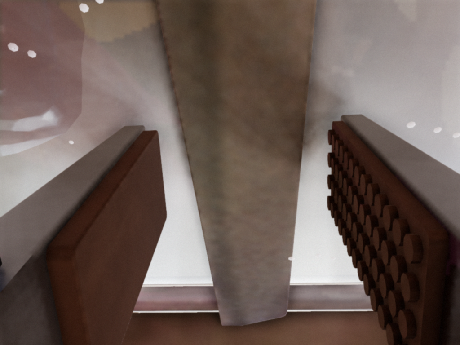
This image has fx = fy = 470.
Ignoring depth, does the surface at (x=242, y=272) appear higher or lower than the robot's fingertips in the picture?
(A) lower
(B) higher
A
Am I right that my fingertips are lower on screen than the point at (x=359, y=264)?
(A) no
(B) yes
A
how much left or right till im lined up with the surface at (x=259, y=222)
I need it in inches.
0.2 inches right.
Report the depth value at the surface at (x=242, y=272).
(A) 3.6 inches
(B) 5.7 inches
B
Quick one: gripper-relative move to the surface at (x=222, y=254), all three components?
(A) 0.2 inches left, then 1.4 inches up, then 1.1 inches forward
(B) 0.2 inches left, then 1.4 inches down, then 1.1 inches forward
B
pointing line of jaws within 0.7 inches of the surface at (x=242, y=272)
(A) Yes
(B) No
B
